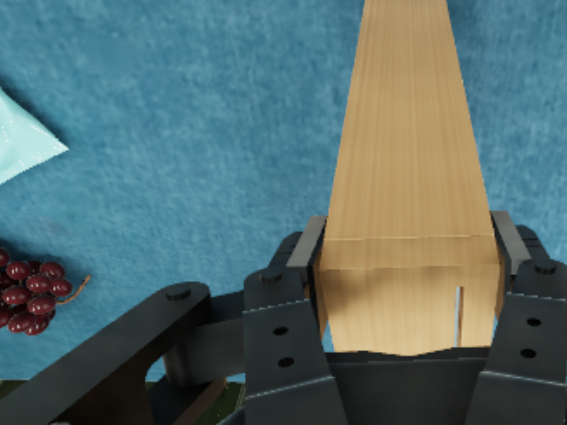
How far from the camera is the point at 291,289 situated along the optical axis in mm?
115

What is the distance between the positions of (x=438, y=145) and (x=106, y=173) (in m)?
0.344

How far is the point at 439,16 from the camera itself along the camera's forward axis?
0.257 m

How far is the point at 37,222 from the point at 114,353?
434mm

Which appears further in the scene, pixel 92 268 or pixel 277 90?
pixel 92 268

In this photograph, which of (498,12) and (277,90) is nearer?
(498,12)

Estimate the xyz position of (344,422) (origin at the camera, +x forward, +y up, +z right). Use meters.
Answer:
(0.064, -0.026, 0.008)

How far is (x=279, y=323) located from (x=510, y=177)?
348 millimetres

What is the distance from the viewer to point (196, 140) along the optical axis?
42.2cm

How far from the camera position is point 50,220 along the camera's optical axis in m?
0.500

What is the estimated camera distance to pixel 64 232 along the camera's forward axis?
1.664 ft

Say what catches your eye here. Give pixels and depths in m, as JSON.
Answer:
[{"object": "wooden coin box", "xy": [407, 284], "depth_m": 0.129}]

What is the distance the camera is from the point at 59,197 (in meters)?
0.482

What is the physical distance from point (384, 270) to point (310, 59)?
26.2 cm

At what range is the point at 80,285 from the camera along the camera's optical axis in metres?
0.531

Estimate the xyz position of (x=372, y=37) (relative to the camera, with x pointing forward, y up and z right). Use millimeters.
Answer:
(245, 85, 44)

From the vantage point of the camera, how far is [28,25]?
0.389 meters

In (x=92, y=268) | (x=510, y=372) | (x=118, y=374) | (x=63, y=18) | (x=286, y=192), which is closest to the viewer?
(x=510, y=372)
